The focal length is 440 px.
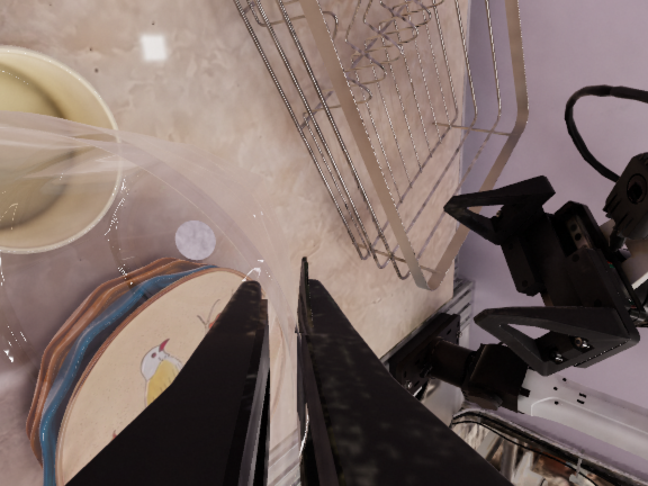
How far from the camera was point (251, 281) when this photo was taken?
77 millimetres

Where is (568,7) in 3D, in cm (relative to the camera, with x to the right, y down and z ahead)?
(35.1, -34.1, 67.4)

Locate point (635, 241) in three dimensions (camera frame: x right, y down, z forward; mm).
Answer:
(210, -1, 321)

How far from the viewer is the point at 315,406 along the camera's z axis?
4.6cm

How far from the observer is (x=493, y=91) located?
30.34 inches

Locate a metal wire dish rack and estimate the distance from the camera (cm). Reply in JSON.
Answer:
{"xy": [342, 86], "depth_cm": 30.7}

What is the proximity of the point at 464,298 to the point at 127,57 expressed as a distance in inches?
29.55

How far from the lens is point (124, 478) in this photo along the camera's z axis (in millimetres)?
32

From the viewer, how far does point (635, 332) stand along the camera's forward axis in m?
0.286

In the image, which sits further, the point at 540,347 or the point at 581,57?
the point at 581,57

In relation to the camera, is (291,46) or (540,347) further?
(291,46)

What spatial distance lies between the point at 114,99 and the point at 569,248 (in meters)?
0.358

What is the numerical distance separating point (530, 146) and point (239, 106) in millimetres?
565

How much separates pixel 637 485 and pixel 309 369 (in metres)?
1.015

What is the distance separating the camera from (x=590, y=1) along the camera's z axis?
0.657 metres

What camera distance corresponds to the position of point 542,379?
2.030ft

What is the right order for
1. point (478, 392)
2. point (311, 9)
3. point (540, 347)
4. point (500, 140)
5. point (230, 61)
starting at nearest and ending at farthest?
point (311, 9), point (540, 347), point (230, 61), point (478, 392), point (500, 140)

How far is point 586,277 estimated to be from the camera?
0.318 metres
